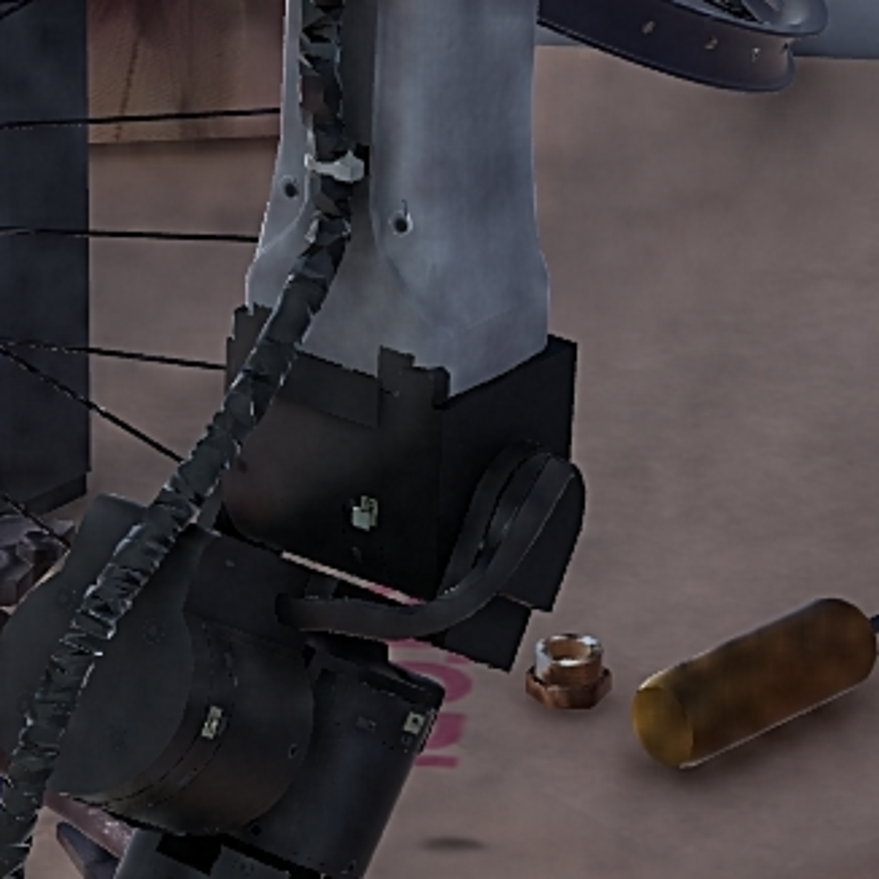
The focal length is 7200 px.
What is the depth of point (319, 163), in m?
1.721
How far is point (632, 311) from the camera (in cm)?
260.2
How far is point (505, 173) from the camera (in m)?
1.749
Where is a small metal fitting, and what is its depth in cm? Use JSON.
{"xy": [562, 680], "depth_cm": 233.2}
